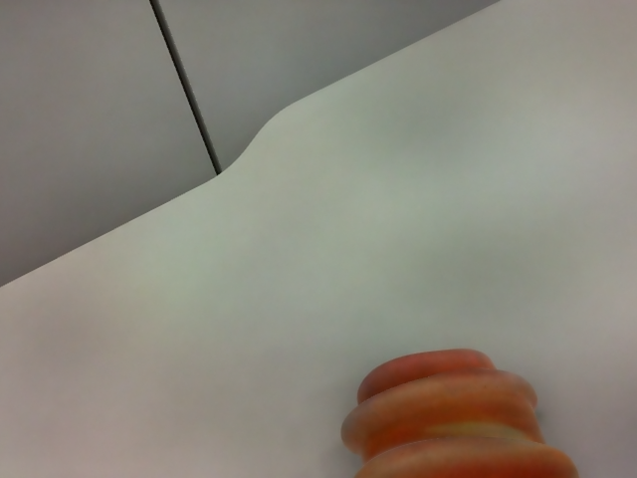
The spot at <608, 216> has a depth from the camera of 29.8 centimeters.
From the look of it, the spot at <499, 41> is 39.0 centimeters from the camera.
The actual distance between the spot at <17, 315> and the spot at <190, 326> is close to 8.3 centimeters.
Measured from the camera, the spot at <100, 54> is 31.7 centimeters away.
